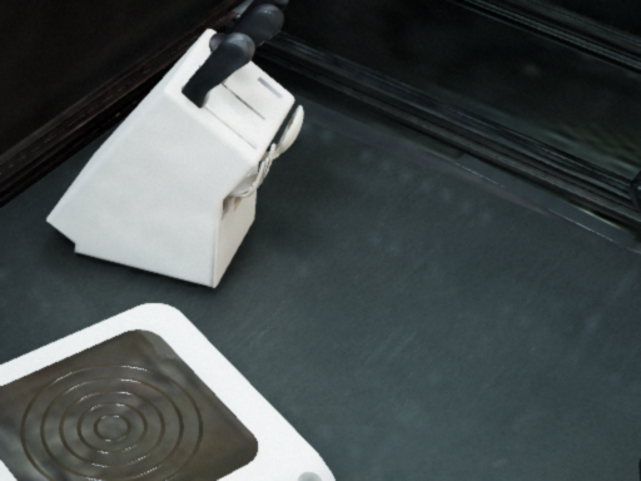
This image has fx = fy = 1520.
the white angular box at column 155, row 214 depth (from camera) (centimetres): 87.2
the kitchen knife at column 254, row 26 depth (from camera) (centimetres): 82.2
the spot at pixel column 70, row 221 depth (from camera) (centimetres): 89.4
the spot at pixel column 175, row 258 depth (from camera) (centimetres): 88.7
